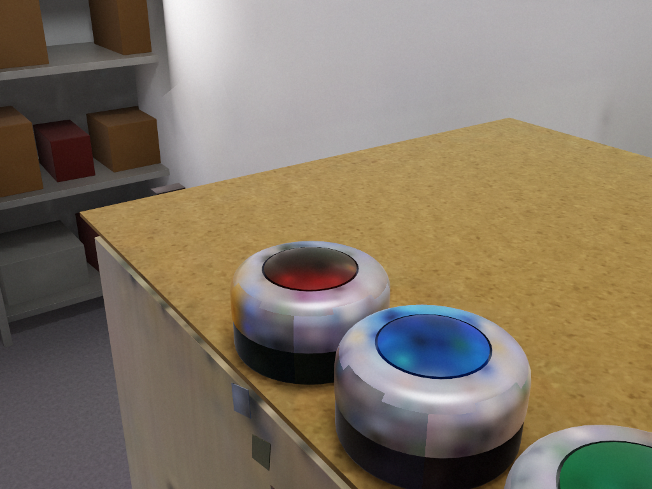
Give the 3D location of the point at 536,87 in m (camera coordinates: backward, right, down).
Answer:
(-1.173, 0.351, -0.262)

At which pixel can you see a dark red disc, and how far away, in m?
[312, 262], 0.309 m

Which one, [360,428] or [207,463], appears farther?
[207,463]

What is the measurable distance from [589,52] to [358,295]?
93.2 cm

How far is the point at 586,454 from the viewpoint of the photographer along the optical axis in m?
0.201

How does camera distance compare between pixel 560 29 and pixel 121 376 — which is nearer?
pixel 121 376

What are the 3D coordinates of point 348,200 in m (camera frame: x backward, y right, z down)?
(-0.489, 0.016, -0.030)

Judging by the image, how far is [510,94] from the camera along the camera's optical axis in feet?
4.009

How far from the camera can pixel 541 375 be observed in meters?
0.303

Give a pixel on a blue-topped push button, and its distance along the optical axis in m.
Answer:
(420, 428), 0.228 m

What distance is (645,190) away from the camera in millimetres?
510

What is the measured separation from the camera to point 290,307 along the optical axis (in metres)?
0.283

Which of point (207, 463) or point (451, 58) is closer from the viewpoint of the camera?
point (207, 463)

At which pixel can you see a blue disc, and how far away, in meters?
[454,357], 0.244 meters

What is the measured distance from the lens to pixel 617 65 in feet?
3.424

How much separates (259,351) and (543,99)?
3.269 ft

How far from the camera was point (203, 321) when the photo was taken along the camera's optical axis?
0.343 metres

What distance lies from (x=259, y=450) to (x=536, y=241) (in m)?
0.221

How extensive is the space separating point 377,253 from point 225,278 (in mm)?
91

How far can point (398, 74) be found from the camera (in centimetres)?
144.9
